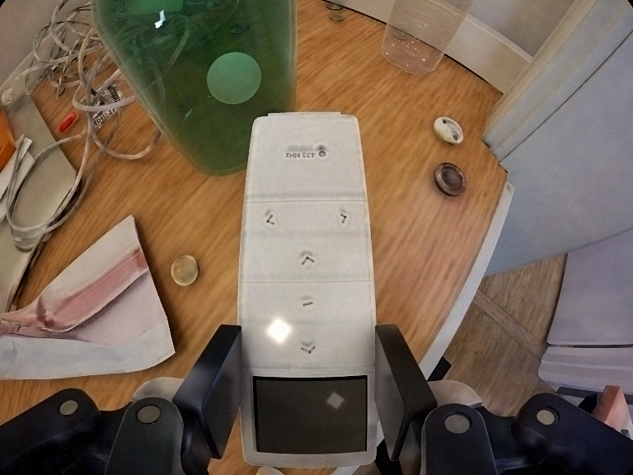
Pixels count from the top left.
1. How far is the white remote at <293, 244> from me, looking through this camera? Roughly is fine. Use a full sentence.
The white remote at <293, 244> is at a depth of 3 inches.
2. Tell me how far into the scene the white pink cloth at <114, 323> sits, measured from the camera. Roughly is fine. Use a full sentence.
From the viewpoint of this photo, the white pink cloth at <114, 323> is 5 inches away.
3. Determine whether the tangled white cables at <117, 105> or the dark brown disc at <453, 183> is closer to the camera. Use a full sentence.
Comparing how far the tangled white cables at <117, 105> and the dark brown disc at <453, 183> are from the camera, the nearer is the tangled white cables.
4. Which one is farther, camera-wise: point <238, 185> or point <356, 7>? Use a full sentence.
Between point <356, 7> and point <238, 185>, the one that lies farther from the camera is point <356, 7>.
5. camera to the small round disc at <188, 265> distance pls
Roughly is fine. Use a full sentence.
The small round disc at <188, 265> appears at a camera distance of 6 inches.
